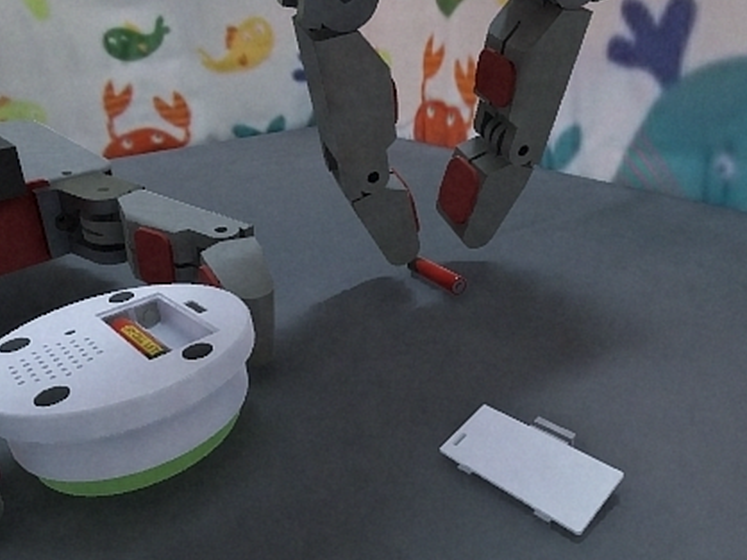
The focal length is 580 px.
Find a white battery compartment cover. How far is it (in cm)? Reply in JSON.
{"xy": [581, 492], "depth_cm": 16.3}
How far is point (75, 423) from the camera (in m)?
0.154
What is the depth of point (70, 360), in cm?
18.0
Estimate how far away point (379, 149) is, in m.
0.251
